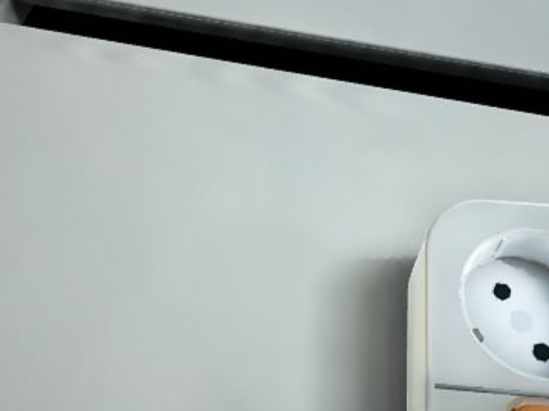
### Is the gap between the camera and point (210, 42) smaller than 90 centimeters?
yes

### What is the distance between the camera and point (84, 228)? Give it in cm.
22.9

### Looking at this photo, what's the depth of point (17, 323)? Give it in cm.
21.5

### What's the camera depth reading for point (324, 255)? Give it in cm.
22.2

### Can you tell me which is farther away, point (228, 155) or point (60, 5)?
point (60, 5)

### What's the range from the camera to point (398, 318)? Give it in cm.
21.2

